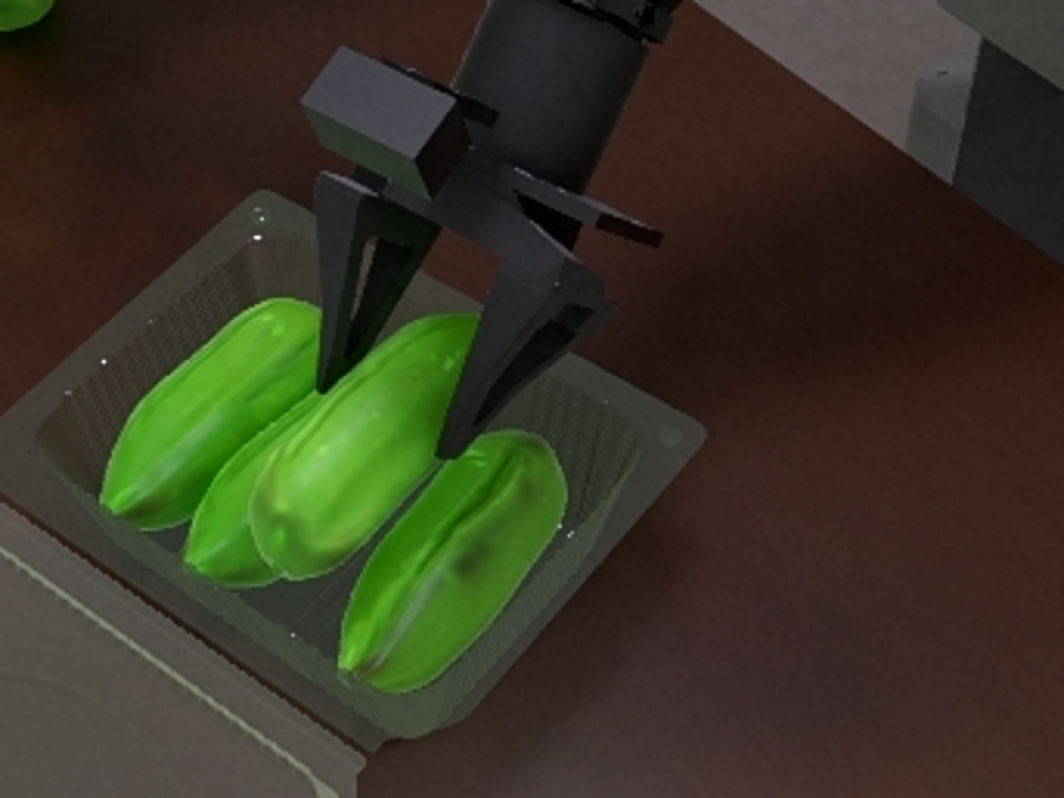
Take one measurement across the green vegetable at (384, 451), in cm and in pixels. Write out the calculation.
True span ≈ 4.5 cm
Edge pixels: (325, 395), (419, 484)
Span in pixels = √((419 − 325)² + (484 − 395)²) = 129 px
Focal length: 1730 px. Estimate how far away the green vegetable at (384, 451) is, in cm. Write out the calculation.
Depth = focal length × true span ÷ span in pixels = 1730 × 4.5 ÷ 129 = 60.3 cm
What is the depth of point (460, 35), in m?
0.866
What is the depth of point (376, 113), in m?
0.499
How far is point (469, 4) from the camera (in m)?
0.881
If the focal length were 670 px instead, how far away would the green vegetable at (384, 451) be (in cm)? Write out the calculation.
Depth = focal length × true span ÷ span in pixels = 670 × 4.5 ÷ 129 = 23.4 cm
